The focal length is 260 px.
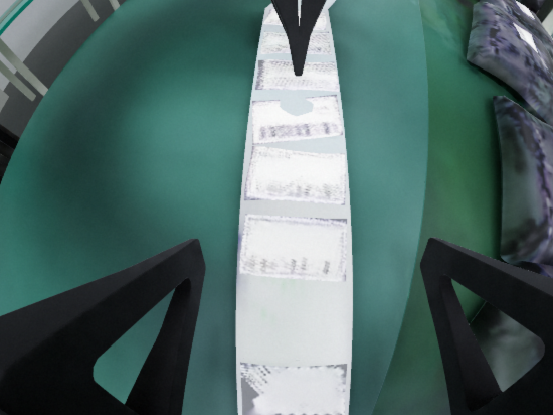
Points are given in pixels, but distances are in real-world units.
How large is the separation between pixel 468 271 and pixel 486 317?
11.5cm

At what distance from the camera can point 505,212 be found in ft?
0.462

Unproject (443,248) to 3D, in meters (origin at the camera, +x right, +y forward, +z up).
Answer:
(0.055, 0.070, -0.013)

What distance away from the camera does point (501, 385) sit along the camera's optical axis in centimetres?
9.0

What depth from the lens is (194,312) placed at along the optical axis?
0.257 ft

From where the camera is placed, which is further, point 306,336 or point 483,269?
point 306,336

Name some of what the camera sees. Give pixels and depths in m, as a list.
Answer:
- labelled black packet (502, 35): 0.169 m
- white label backing strip (263, 319): 0.125 m

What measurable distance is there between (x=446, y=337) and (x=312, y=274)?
7.7cm

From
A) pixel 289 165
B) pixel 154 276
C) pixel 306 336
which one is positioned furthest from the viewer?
pixel 289 165

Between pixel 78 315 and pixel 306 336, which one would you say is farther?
pixel 306 336

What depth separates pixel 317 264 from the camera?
13.1 cm

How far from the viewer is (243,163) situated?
151mm

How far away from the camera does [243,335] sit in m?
0.123

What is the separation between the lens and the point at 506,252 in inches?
5.16

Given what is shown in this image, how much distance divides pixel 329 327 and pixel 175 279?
9.0 centimetres

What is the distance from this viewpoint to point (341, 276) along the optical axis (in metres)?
0.128

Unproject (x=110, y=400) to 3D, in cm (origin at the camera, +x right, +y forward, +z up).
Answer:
(-3.4, 3.2, -3.7)
